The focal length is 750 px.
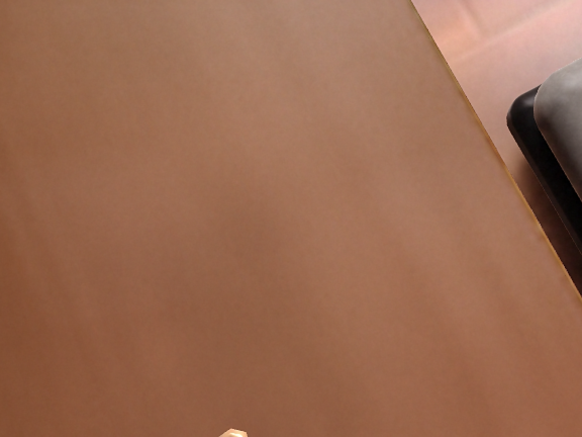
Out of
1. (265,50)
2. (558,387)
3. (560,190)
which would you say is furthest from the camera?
(560,190)

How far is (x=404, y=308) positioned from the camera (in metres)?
0.202

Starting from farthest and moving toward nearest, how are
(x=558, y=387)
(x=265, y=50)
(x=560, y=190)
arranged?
(x=560, y=190) > (x=265, y=50) > (x=558, y=387)

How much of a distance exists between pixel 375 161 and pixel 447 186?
21 millimetres

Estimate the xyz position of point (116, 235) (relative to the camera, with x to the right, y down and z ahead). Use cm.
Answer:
(-5.1, 0.5, 21.6)

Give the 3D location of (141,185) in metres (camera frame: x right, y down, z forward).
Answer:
(-0.043, -0.010, 0.216)

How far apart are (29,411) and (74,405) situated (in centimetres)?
1.4

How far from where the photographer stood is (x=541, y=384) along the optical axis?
196 mm

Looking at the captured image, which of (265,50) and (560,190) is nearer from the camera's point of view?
(265,50)

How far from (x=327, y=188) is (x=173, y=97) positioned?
53 mm

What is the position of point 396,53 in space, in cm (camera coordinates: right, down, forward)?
(3.0, -4.6, 21.1)

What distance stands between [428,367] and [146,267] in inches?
3.28

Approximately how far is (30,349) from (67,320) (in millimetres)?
14

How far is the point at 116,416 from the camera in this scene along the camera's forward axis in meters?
0.210

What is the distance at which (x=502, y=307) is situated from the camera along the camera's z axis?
0.199 metres

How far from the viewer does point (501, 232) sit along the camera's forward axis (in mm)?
201

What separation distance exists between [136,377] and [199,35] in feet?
0.329

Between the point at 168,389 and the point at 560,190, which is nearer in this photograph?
the point at 168,389

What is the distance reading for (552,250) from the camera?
199 millimetres

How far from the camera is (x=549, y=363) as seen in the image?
196 millimetres

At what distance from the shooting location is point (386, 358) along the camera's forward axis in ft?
0.661

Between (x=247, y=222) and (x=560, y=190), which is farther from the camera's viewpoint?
(x=560, y=190)

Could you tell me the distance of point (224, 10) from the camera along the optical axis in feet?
0.719
